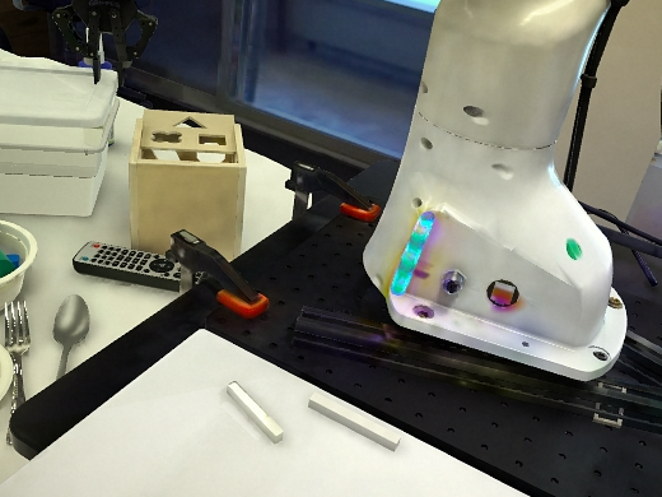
Operator: Give me the depth of the remote control located at [99, 260]. Answer in a sentence.
Robot: From where the picture was taken, the remote control located at [99, 260] is about 820 mm away.
Operator: Distance of the wooden shape sorter located at [172, 193] from the lens? Answer in a sentence.
Robot: The wooden shape sorter located at [172, 193] is at a depth of 823 mm.
Operator: I'd like to know the distance between the wooden shape sorter located at [172, 193] and the remote control located at [99, 260]. Answer in a sentence.
Robot: The vector from the wooden shape sorter located at [172, 193] to the remote control located at [99, 260] has a length of 120 mm.
Operator: As seen in the photo, which lies farther from the camera: the spot at pixel [648, 368] or the spot at pixel [22, 91]? Answer in a sentence.
Robot: Comparing the spot at pixel [648, 368] with the spot at pixel [22, 91], the object at greater depth is the spot at pixel [22, 91].
Operator: Work out how far the spot at pixel [228, 316] is from the camera's viewpoint. Answer in a sentence.
Robot: The depth of the spot at pixel [228, 316] is 550 mm.
Operator: Range to the spot at pixel [513, 241]? Answer in a sentence.
Robot: From the viewpoint of this photo, the spot at pixel [513, 241] is 465 mm away.
